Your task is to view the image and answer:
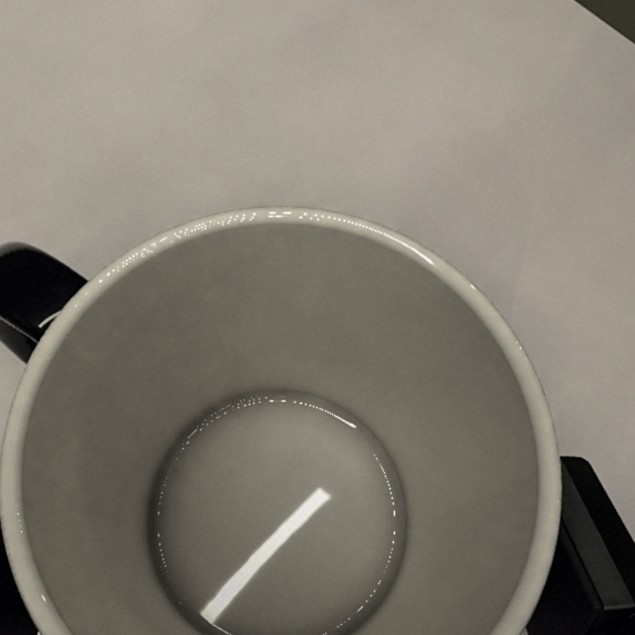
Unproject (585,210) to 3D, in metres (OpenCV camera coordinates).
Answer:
(0.106, -0.042, 0.246)

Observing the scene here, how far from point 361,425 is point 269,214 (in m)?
0.094

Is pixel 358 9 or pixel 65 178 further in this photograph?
pixel 358 9

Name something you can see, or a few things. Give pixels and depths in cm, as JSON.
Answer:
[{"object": "black mug", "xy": [221, 487], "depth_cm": 17.0}]

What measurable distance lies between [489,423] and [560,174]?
0.581 ft

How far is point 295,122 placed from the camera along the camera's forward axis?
0.251 meters

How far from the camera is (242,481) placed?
6.73 inches

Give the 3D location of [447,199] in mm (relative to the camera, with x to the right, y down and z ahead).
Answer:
(51, -46, 243)

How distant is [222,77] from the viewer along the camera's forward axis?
25.7cm

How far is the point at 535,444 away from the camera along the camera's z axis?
0.090 m

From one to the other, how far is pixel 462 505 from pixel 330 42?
21.7cm

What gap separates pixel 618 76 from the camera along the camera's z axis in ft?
0.892

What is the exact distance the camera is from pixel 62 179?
0.767ft

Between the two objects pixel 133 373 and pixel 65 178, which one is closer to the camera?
pixel 133 373

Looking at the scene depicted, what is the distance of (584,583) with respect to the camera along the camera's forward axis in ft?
0.268

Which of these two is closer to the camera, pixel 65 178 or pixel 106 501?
pixel 106 501

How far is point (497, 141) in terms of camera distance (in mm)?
255

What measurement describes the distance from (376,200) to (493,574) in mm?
173
